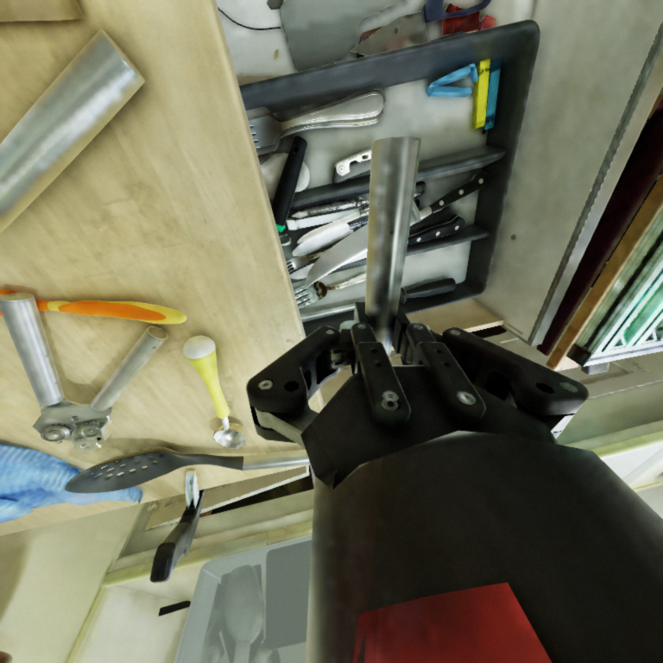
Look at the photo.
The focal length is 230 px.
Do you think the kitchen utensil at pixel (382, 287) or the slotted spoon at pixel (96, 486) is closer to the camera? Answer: the kitchen utensil
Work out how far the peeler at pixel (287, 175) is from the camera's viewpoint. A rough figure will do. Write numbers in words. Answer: thirty centimetres
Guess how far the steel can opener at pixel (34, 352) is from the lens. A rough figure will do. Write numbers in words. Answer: nineteen centimetres
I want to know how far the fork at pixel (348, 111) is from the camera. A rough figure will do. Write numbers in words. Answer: twenty-eight centimetres
